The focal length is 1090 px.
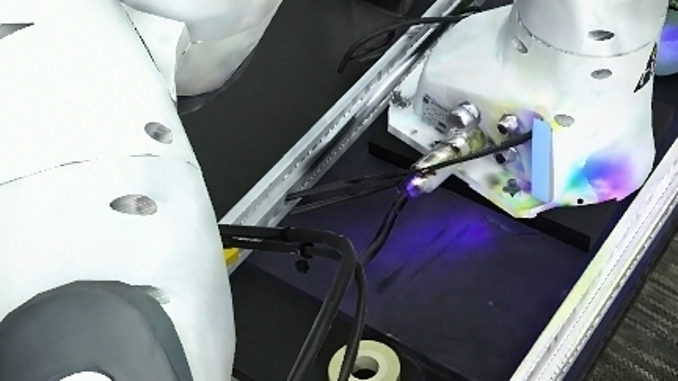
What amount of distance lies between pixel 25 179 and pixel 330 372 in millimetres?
418

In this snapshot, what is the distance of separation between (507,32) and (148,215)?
480 millimetres

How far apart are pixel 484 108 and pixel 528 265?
12.6 centimetres

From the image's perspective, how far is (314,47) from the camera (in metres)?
1.034

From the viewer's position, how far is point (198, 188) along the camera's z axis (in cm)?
42.5

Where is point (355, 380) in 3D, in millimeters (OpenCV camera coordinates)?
(12, 131, 765)

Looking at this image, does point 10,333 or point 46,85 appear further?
point 46,85

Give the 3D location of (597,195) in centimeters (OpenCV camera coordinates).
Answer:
(20.1, 0.4, 84.0)

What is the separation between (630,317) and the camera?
1878 mm

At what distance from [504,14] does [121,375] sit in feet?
1.924

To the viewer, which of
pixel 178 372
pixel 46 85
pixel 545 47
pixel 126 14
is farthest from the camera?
pixel 545 47

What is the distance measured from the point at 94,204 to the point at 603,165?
528 mm

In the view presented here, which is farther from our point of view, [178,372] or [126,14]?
[126,14]

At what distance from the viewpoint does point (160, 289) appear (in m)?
0.360

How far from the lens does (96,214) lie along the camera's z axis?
1.250 feet

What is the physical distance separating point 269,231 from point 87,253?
13.5 centimetres

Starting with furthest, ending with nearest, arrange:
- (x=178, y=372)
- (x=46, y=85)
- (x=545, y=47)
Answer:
(x=545, y=47)
(x=46, y=85)
(x=178, y=372)

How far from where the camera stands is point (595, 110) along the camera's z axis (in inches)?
31.15

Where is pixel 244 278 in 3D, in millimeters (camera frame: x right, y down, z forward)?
(-72, 67, 851)

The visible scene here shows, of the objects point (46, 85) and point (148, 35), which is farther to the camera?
point (148, 35)

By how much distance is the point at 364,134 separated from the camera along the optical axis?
93.5 cm

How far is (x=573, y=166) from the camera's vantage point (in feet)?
2.693

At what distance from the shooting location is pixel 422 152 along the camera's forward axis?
89.2cm
